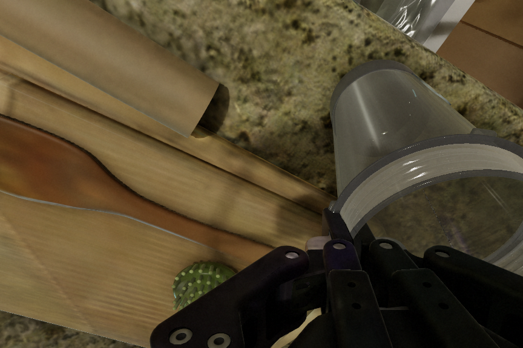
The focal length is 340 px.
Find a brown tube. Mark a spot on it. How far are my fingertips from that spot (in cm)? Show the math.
Where the fingertips would meet: at (339, 225), depth ≈ 17.3 cm
Brown tube: at (148, 78), depth ≈ 21.9 cm
Ahead = object depth - fingertip depth = 21.9 - 17.3 = 4.6 cm
Right of the fingertips ≈ -11.6 cm
Down from the fingertips ≈ -8.8 cm
Total distance = sqrt(ahead^2 + right^2 + down^2) = sqrt(4.6^2 + (-11.6)^2 + (-8.8)^2) = 15.3 cm
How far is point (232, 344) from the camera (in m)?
0.08
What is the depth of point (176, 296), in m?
0.34
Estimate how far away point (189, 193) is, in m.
0.29
